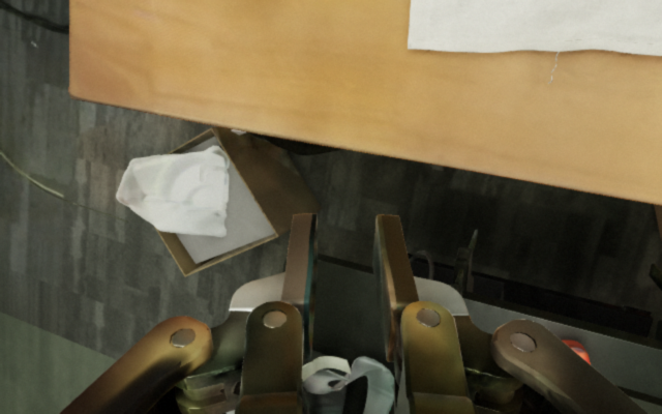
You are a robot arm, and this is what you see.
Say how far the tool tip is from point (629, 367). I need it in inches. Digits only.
16.5
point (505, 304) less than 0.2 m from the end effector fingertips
No.
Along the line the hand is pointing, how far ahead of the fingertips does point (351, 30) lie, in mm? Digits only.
281
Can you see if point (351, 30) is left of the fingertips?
No.
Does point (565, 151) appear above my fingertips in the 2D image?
Yes.
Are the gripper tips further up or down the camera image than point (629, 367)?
Up.
